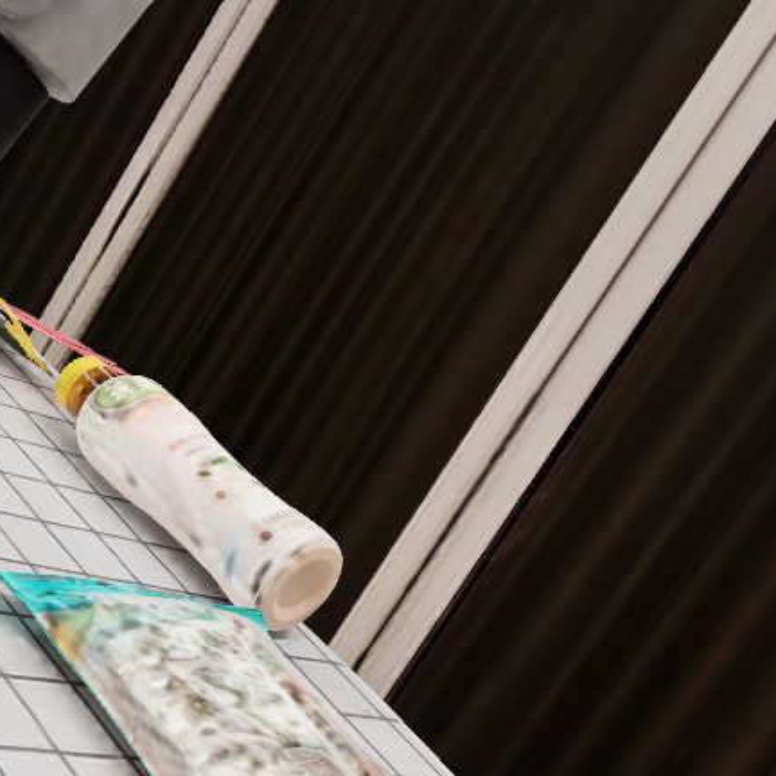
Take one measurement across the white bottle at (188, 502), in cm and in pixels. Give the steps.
Actual span ≈ 5.5 cm
Opposite edges: (165, 529), (230, 456)
Apparent span = √((230 − 165)² + (529 − 456)²) = 98 px
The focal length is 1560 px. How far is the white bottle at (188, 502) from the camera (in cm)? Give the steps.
Distance from the camera = focal length × actual span / apparent span = 1560 × 5.5 / 98 = 87.6 cm
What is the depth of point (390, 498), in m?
1.288
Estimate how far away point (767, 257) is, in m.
1.153
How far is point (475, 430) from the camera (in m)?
1.234
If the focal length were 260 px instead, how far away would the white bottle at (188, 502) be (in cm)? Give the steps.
Distance from the camera = focal length × actual span / apparent span = 260 × 5.5 / 98 = 14.6 cm
